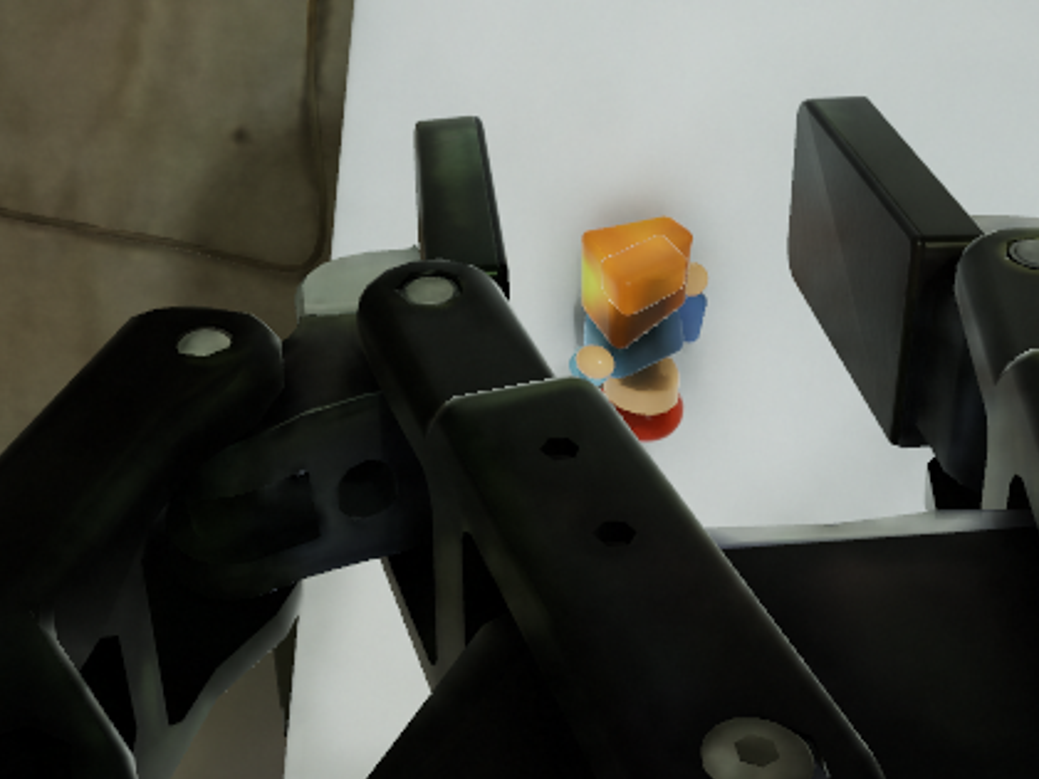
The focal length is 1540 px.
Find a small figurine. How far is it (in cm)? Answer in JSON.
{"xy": [624, 327], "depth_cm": 22.6}
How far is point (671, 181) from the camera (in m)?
0.231
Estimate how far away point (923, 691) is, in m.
0.086
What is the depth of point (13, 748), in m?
0.083
